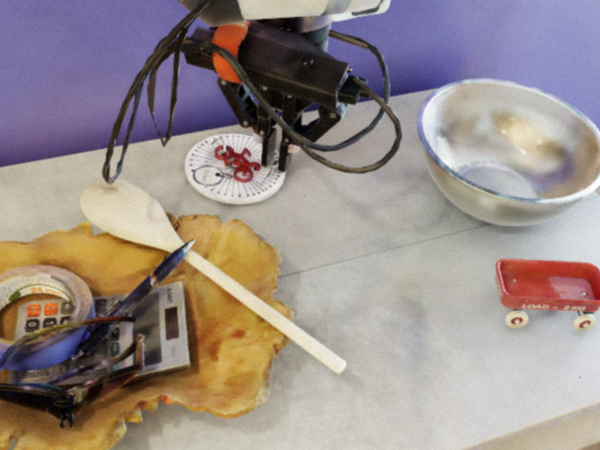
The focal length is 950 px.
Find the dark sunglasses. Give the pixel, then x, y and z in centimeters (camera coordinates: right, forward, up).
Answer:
(84, 393), at (-15.9, 70.6, -12.4)

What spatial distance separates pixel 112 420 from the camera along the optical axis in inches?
27.77

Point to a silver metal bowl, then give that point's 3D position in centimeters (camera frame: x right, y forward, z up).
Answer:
[493, 168], at (21.1, 103.9, 6.2)

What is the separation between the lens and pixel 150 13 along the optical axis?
922 mm

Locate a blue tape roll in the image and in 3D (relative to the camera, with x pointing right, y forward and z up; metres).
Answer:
(74, 293), at (-0.184, 0.780, -0.056)

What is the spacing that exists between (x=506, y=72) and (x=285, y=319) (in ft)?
1.944

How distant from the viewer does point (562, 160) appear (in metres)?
1.018

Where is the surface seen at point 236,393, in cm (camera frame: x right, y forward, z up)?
(-4.9, 74.0, -13.0)

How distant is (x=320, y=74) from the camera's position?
0.796 meters

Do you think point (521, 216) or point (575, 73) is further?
point (575, 73)

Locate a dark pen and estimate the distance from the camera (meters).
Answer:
[119, 310], 0.774 meters

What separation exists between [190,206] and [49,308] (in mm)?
196

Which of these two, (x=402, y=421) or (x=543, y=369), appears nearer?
(x=402, y=421)

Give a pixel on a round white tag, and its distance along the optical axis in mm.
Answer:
(211, 173), 969 mm

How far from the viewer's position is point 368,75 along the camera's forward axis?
1113mm

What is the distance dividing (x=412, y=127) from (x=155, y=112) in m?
0.288

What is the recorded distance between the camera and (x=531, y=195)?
1.013 m

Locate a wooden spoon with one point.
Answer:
(124, 206)

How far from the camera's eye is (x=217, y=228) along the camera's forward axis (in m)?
0.867

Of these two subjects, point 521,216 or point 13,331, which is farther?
point 521,216

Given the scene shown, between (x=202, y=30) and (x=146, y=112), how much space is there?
0.663 ft

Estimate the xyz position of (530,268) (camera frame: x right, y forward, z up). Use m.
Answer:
(0.215, 0.889, -0.041)

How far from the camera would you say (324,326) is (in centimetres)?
85.5
